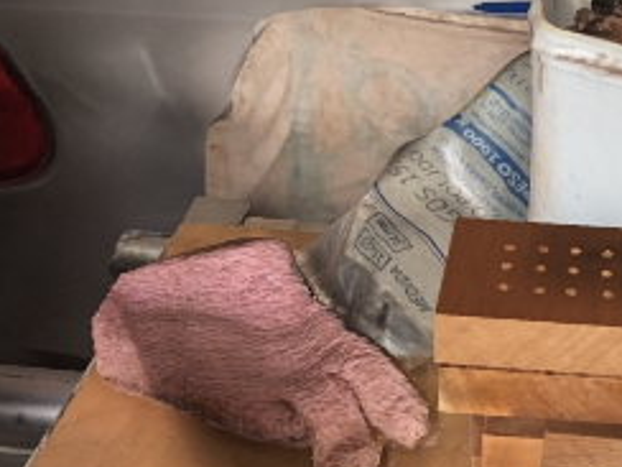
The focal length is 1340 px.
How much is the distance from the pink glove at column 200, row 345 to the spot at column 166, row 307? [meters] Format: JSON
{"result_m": 0.048}
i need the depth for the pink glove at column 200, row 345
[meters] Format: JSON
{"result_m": 0.622}
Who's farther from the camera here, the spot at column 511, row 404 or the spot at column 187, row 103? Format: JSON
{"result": "spot at column 187, row 103"}
